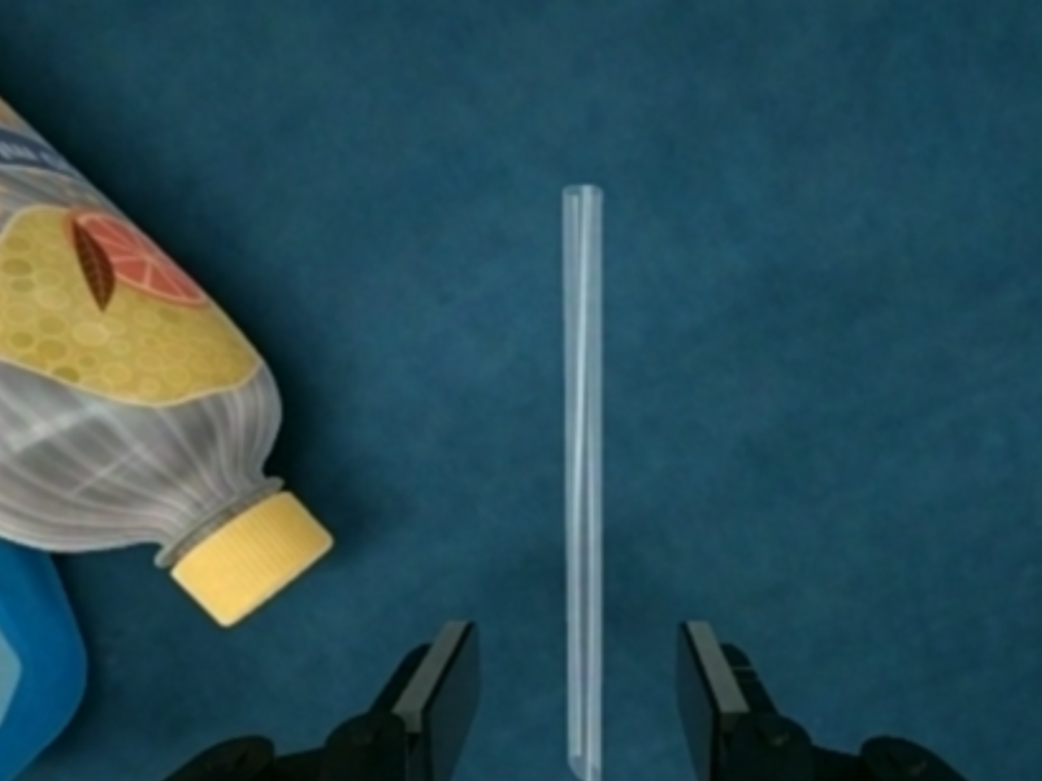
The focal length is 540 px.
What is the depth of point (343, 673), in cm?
18.1
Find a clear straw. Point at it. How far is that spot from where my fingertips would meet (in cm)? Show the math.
Where the fingertips would meet: pixel (577, 667), depth: about 12.9 cm
Clear straw: pixel (586, 315), depth: about 15.1 cm
Ahead = object depth - fingertip depth = 15.1 - 12.9 = 2.2 cm
Right of the fingertips: about 0.2 cm
Down from the fingertips: about -8.9 cm
Distance = sqrt(ahead^2 + right^2 + down^2) = sqrt(2.2^2 + 0.2^2 + (-8.9)^2) = 9.2 cm
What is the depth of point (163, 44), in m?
0.148
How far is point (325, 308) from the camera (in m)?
0.160
